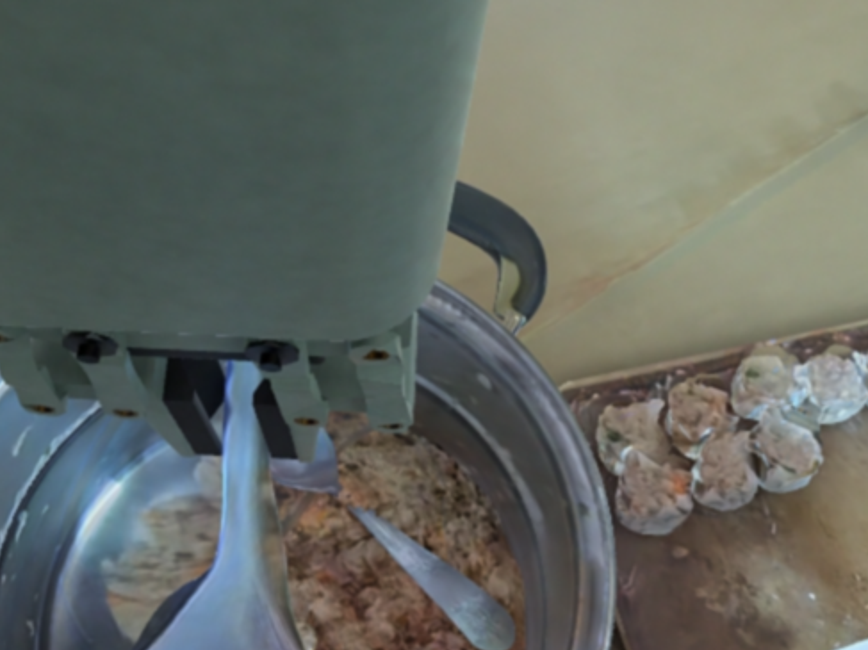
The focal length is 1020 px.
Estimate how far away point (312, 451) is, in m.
0.280
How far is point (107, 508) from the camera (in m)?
0.515
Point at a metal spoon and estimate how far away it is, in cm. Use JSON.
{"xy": [458, 602], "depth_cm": 45.4}
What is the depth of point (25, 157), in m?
0.123
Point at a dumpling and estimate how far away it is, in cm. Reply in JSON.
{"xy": [658, 504], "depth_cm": 48.0}
